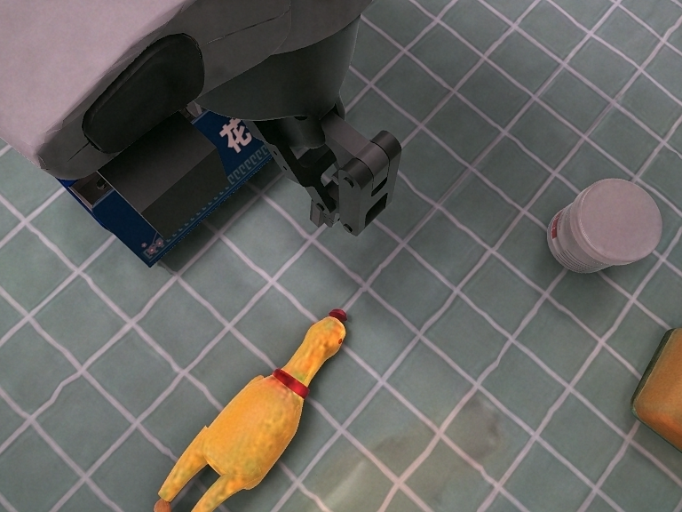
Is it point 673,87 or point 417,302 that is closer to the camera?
point 417,302

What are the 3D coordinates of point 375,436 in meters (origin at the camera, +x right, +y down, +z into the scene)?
(0.021, 0.112, 0.312)

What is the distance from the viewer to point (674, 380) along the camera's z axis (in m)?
0.306

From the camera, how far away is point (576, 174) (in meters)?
0.367

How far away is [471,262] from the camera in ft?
1.128

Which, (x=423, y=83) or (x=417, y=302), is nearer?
(x=417, y=302)

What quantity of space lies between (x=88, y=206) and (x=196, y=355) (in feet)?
0.360

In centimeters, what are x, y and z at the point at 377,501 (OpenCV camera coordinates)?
(2.2, 14.8, 30.3)

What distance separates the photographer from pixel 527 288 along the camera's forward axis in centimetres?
34.2

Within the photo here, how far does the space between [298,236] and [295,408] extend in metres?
0.112

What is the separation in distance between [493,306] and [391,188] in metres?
0.150

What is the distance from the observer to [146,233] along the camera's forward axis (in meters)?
0.293

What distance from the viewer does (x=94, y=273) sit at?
32.3cm

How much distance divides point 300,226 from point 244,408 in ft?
0.406

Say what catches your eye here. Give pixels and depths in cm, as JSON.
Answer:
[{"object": "yellow rubber chicken", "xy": [243, 445], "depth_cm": 27.4}]

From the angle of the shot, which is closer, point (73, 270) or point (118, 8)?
point (118, 8)

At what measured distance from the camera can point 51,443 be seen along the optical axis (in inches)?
11.67

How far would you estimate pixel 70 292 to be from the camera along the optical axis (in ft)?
1.046
